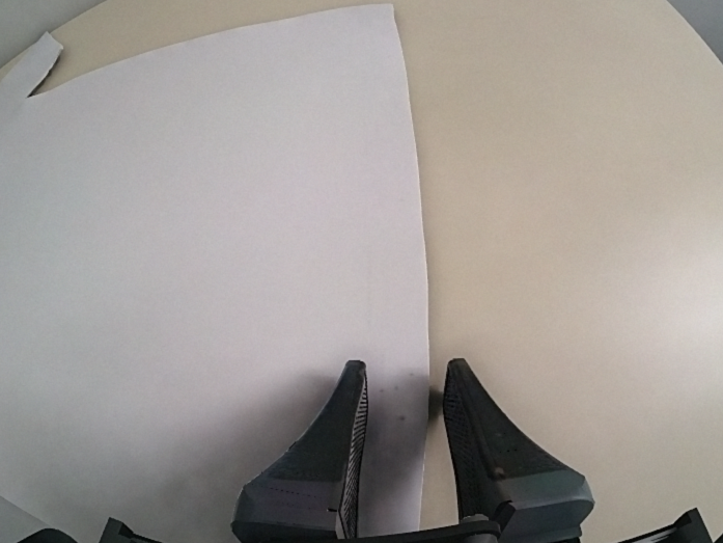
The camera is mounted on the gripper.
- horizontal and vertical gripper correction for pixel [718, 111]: 284 millimetres to the right / 132 millimetres up
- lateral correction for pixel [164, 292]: 111 millimetres to the left
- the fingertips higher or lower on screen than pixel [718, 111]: Lower
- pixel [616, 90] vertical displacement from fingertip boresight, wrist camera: 119 millimetres up
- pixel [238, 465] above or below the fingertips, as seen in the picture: Below
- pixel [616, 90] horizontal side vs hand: Right
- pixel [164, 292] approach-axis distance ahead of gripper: 31 millimetres
